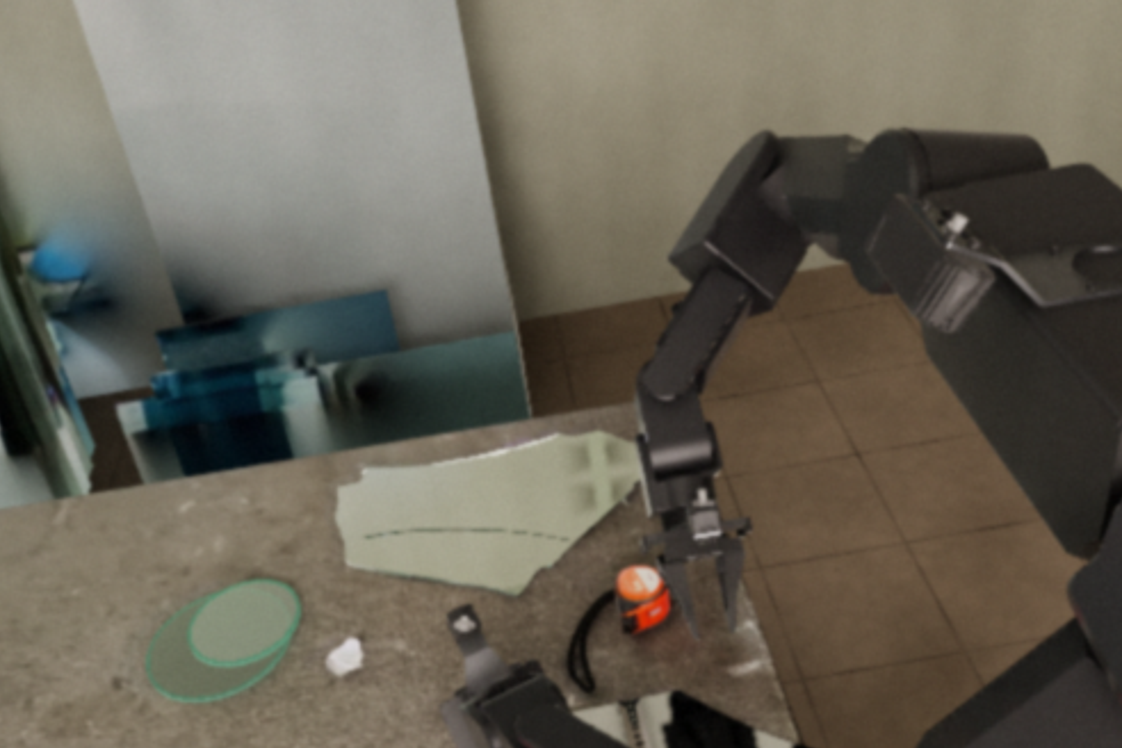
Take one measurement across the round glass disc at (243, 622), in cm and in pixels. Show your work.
Physical span ≈ 12.8 cm
Opposite edges: (191, 649), (296, 596)
Span in pixels = √((296 − 191)² + (649 − 596)²) = 118 px
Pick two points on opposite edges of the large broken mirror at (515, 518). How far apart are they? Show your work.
Physical span ≈ 34.4 cm
Opposite edges: (344, 549), (622, 500)
Span in pixels = √((622 − 344)² + (549 − 500)²) = 282 px
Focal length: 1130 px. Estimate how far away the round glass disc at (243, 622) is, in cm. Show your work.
Distance = focal length × physical span / span in pixels = 1130 × 12.8 / 118 = 122.6 cm
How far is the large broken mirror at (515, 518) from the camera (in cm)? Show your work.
Distance = focal length × physical span / span in pixels = 1130 × 34.4 / 282 = 137.8 cm
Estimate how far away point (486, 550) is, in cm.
134.1
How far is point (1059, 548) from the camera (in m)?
2.235
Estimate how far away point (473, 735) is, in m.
1.007
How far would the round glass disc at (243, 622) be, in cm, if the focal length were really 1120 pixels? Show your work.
Distance = focal length × physical span / span in pixels = 1120 × 12.8 / 118 = 121.5 cm
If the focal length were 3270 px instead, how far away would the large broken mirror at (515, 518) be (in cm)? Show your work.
Distance = focal length × physical span / span in pixels = 3270 × 34.4 / 282 = 398.9 cm
